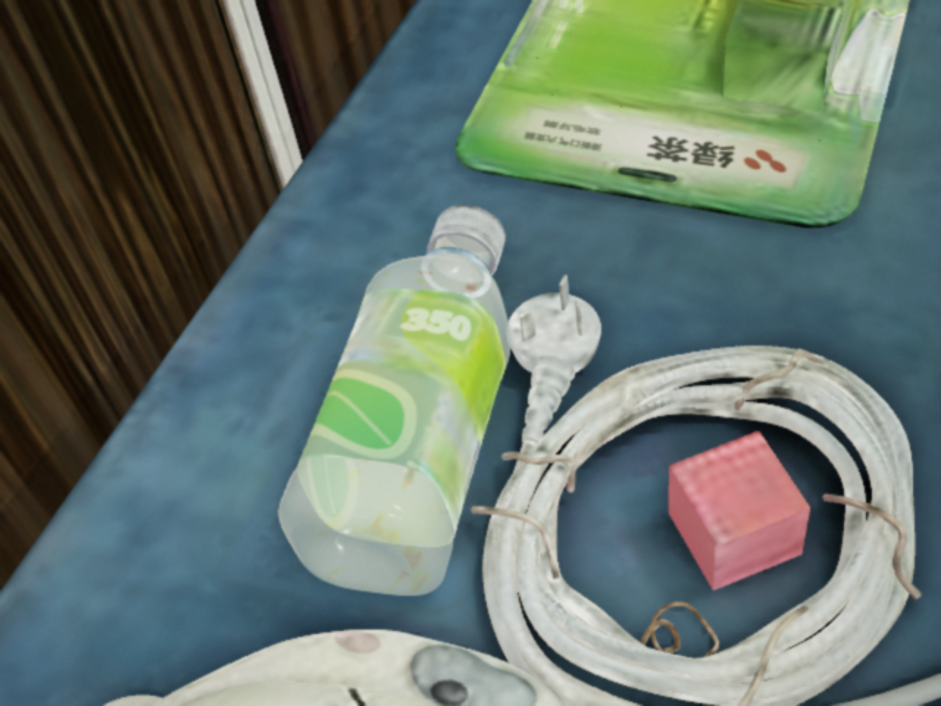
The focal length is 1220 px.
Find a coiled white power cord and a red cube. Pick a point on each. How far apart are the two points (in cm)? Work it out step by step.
Coiled white power cord: pixel (800, 671), depth ≈ 39.7 cm
Red cube: pixel (753, 509), depth ≈ 41.9 cm
Offset across the image ≈ 5.1 cm
Depth offset = 41.9 - 39.7 = 2.2 cm
Distance = sqrt(offset across the image^2 + depth offset^2) = sqrt(5.1^2 + 2.2^2) = 5.6 cm
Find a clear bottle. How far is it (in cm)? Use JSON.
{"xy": [346, 503], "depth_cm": 41.0}
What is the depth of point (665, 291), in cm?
52.8
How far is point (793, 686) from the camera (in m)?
0.39
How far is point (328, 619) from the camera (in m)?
0.45
